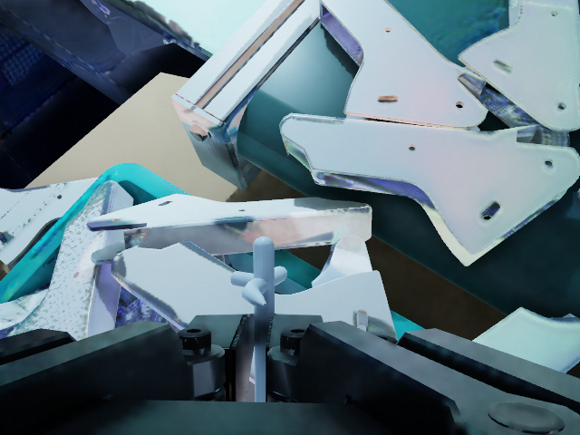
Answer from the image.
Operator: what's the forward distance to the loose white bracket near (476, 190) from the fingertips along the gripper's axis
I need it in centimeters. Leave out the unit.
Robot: 9
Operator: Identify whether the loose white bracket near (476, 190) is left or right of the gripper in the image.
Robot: right
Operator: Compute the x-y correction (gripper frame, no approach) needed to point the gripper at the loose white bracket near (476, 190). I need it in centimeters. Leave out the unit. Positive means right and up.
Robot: [10, 4]
